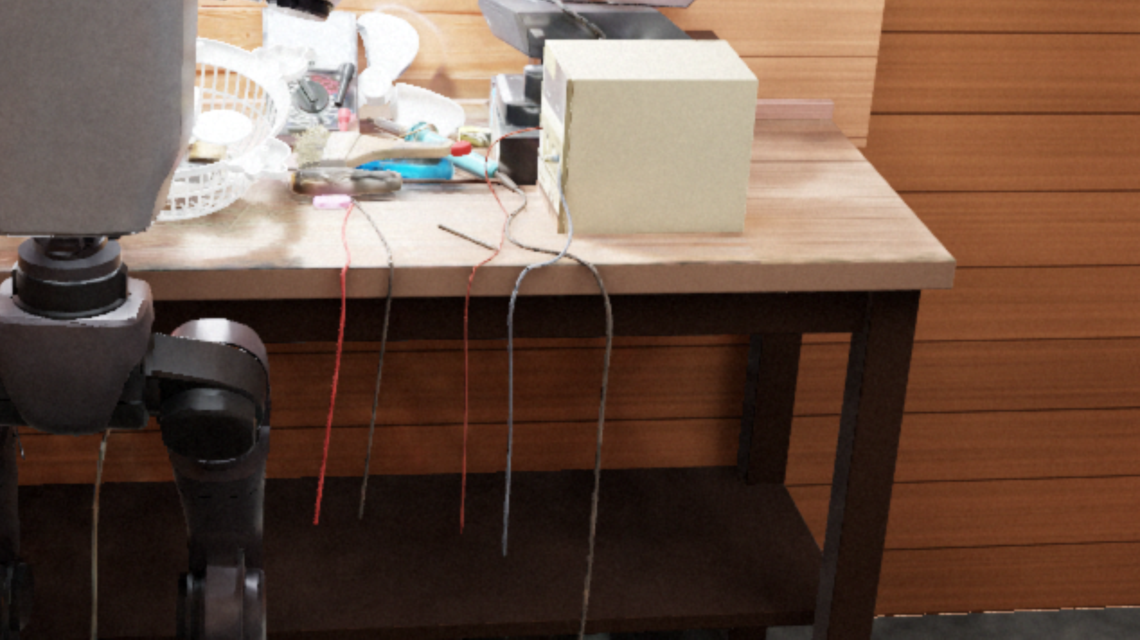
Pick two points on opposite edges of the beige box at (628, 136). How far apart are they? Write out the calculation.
Actual span ≈ 21.9 cm
Endpoints: (539, 136), (753, 136)
Span in pixels = 753 - 539 = 214 px
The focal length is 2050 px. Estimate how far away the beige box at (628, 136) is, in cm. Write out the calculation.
Distance from the camera = focal length · actual span / span in pixels = 2050 · 21.9 / 214 = 209.8 cm
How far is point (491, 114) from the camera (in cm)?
227.6
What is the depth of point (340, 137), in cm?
214.7
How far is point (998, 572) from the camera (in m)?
2.711
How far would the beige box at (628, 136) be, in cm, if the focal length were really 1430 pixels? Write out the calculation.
Distance from the camera = focal length · actual span / span in pixels = 1430 · 21.9 / 214 = 146.3 cm
